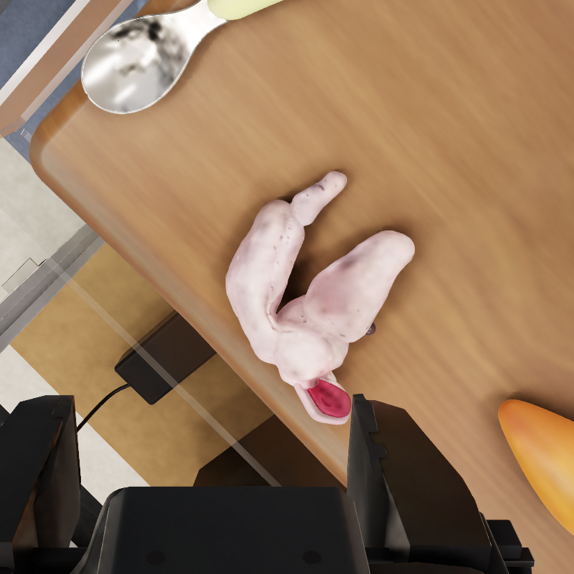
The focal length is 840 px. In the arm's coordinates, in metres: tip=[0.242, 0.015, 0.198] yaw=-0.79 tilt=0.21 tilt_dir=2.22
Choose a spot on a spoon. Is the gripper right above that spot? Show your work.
Spoon: pixel (148, 41)
Spot straight below the gripper: (289, 242)
Gap right in the image ~ -0.049 m
Gap up in the image ~ 0.060 m
Image right, in the arm's axes = (cos(yaw), sin(yaw)) = (cos(-0.79), sin(-0.79)) = (0.704, -0.710)
Image up, in the arm's axes = (-sin(yaw), cos(yaw)) = (0.710, 0.704)
Move = gap right * image right + gap up * image up = -0.049 * (0.704, -0.710) + 0.060 * (0.710, 0.704) = (0.008, 0.077) m
Target = tip + move = (0.242, 0.015) + (0.008, 0.077) = (0.250, 0.092) m
Distance to move = sqrt(0.008**2 + 0.077**2) = 0.077 m
Lined up (within 0.02 m)? 0.077 >= 0.02, so no
